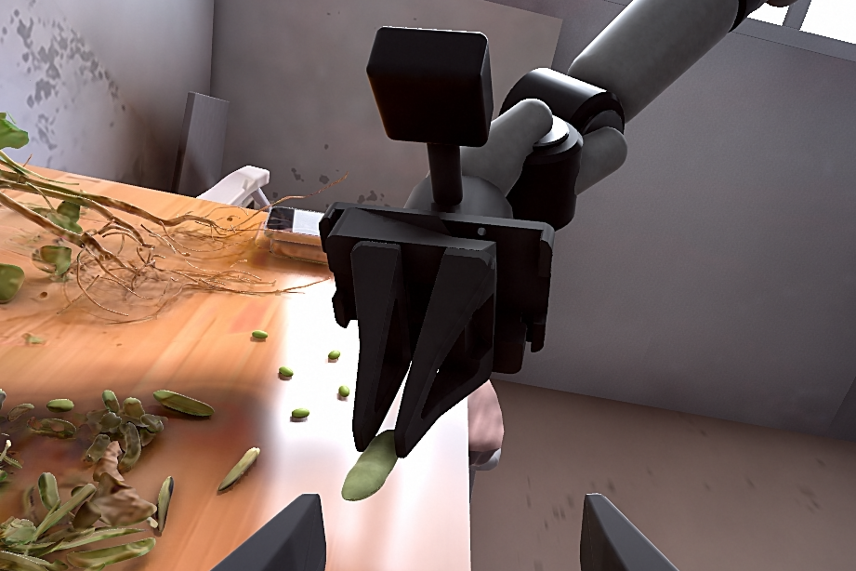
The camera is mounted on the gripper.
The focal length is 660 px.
Query: how much further does the gripper need to advance to be level with the green pod at (383,447)
In centimetres, please. Answer in JSON.
Result: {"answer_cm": 10}
Query: Find the offset of the spot at (468,155) from the fingertip point, expressed in the gripper frame. In centimetres, please. Answer in JSON. Positive means right and up and forward.
Result: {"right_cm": 0, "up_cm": 1, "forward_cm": 24}
Query: 80 cm forward along the gripper axis — would that still leave it short of the spot at (513,92)? Answer in JSON.
Result: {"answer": false}
Query: how much do we shift the wrist sideways to center the fingers on the green pod at (383,447)
In centimetres, please. Answer in JSON. Count right as positive.
Result: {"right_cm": -3}
Query: how much do we shift the wrist sideways to center the fingers on the spot at (513,92)
In centimetres, please. Answer in JSON. Count right as positive.
Result: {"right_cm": 3}
